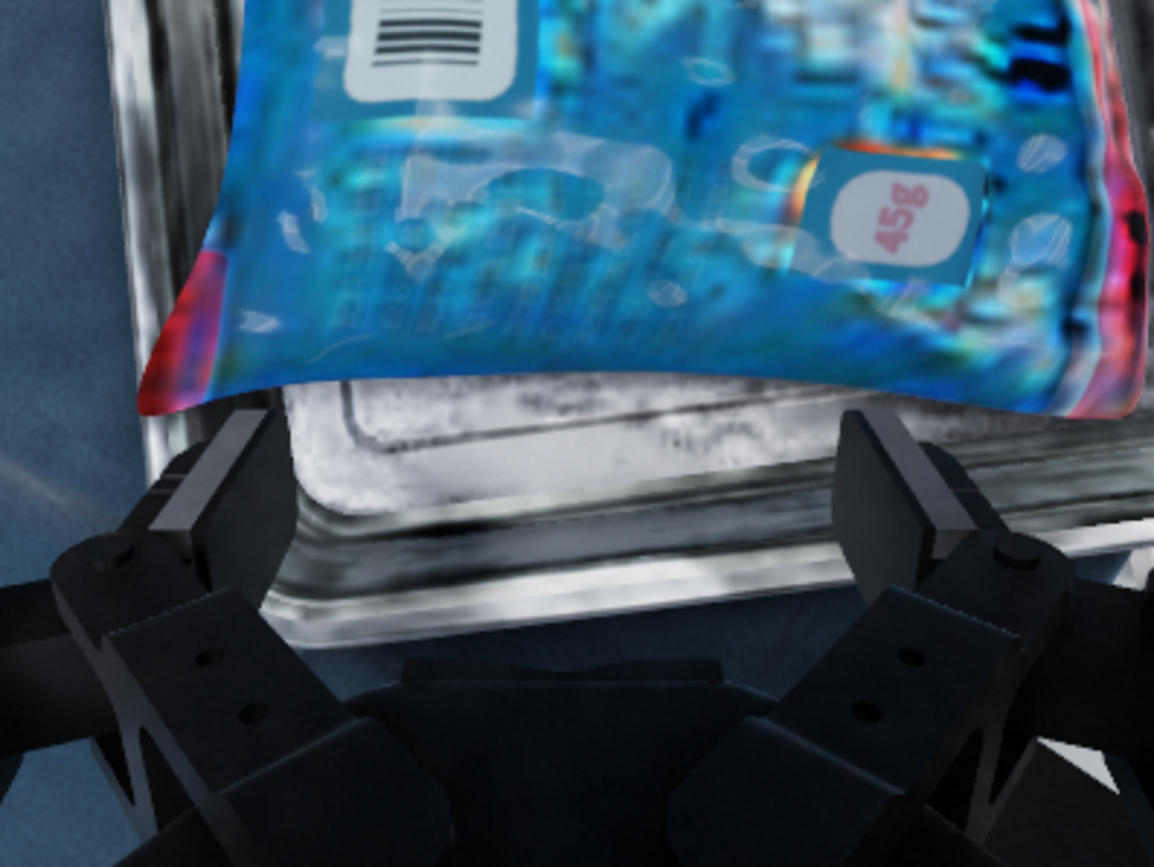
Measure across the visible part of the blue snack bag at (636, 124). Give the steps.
Actual size ≈ 17.1 cm
Endpoints: (232, 124), (1127, 126)
Size in pixels = √((1127 - 232)² + (126 - 124)²) = 895 px
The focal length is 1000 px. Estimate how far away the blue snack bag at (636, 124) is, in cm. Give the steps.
Distance from the camera = focal length × actual size / size in pixels = 1000 × 17.1 / 895 = 19.1 cm
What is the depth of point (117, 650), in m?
0.088
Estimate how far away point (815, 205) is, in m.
0.185
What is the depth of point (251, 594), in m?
0.136
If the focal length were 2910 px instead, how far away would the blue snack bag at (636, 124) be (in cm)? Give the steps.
Distance from the camera = focal length × actual size / size in pixels = 2910 × 17.1 / 895 = 55.6 cm
